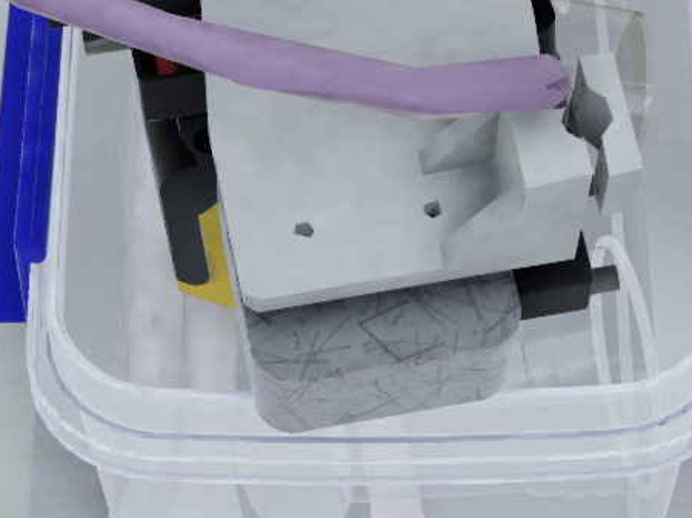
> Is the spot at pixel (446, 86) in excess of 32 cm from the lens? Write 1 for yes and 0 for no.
1
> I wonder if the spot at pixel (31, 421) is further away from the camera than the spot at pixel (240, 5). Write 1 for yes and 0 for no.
1
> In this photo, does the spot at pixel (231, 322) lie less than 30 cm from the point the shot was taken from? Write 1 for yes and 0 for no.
0
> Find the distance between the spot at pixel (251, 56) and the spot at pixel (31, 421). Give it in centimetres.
approximately 20.6 cm
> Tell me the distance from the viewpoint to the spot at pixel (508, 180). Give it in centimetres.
approximately 46.4 cm
